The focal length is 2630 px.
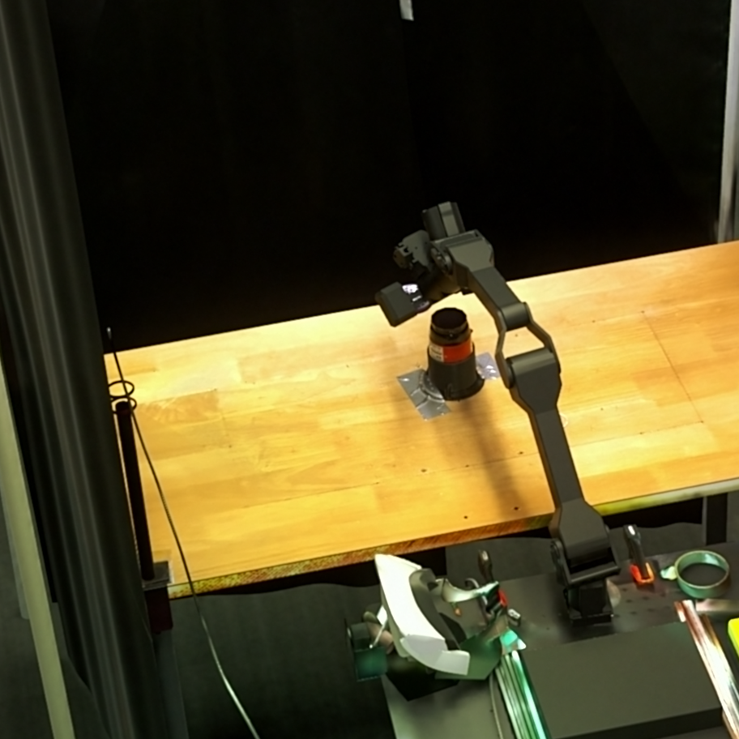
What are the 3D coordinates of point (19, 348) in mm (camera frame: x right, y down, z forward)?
(-611, -36, 4594)

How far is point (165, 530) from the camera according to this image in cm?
412.9

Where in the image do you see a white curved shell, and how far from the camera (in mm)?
[398, 597], 3727 mm

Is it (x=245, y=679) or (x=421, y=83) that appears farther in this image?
(x=245, y=679)

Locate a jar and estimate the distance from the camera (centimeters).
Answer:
(448, 338), 427.2 centimeters

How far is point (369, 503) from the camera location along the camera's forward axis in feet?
13.60

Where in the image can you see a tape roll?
(723, 584)

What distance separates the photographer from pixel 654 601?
3961 mm

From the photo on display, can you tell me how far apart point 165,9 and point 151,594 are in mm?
1020

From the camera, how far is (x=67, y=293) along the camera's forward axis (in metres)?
3.48

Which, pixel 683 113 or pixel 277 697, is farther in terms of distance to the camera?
pixel 277 697

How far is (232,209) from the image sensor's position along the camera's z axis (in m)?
4.65

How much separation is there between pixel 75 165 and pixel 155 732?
1.13m

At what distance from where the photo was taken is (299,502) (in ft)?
13.64

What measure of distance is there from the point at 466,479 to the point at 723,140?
0.94m

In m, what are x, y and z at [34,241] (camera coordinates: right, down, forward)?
(-0.468, -0.179, 3.669)

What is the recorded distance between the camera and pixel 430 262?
13.517 feet

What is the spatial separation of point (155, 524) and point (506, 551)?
4.301ft

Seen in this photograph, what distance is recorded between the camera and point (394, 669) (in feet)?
12.73

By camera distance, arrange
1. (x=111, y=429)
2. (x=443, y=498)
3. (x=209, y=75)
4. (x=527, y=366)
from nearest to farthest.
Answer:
1. (x=111, y=429)
2. (x=527, y=366)
3. (x=443, y=498)
4. (x=209, y=75)
